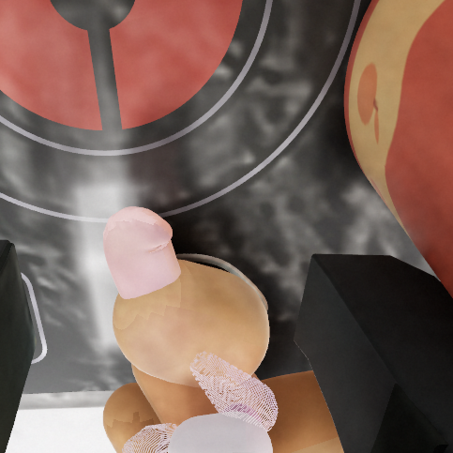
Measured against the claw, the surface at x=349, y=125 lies right.
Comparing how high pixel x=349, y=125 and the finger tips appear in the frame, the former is higher.
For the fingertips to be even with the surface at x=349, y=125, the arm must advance 2 centimetres.
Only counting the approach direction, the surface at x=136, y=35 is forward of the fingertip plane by 2 centimetres.
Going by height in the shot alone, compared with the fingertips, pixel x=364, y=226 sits higher.
